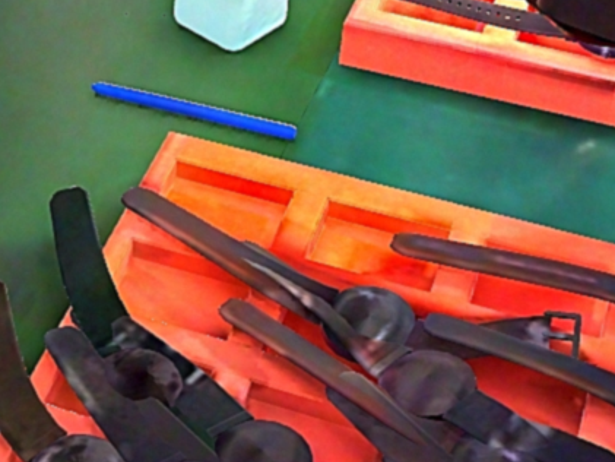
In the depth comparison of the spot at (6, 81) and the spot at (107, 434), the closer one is the spot at (107, 434).
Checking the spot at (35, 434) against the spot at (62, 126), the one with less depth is the spot at (35, 434).
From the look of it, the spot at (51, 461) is 71 centimetres from the camera.
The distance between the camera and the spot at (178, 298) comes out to 82 centimetres.
